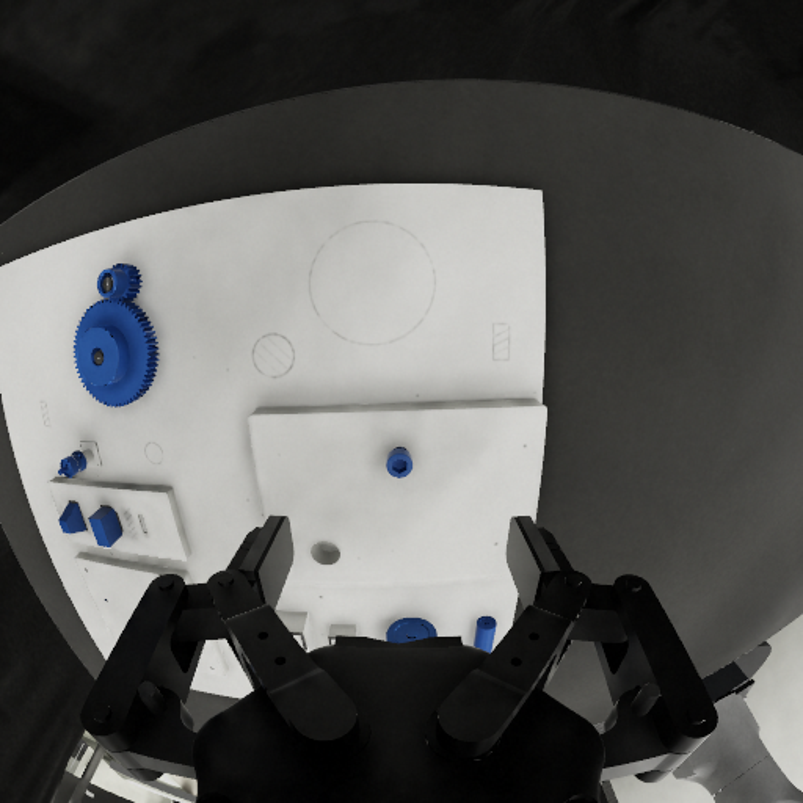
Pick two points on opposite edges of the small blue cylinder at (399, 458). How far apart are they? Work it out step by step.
Actual size: about 1.4 cm
Endpoints: (399, 447), (399, 478)
Size in the image = 478 - 447 = 31 px
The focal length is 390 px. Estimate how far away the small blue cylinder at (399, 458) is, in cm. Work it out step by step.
Distance from the camera = focal length * actual size / size in the image = 390 * 1.4 / 31 = 17.6 cm
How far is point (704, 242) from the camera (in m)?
0.187
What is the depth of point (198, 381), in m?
0.193
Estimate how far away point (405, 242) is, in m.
0.180
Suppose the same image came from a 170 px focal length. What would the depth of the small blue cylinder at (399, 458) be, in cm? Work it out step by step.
Distance from the camera = focal length * actual size / size in the image = 170 * 1.4 / 31 = 7.7 cm
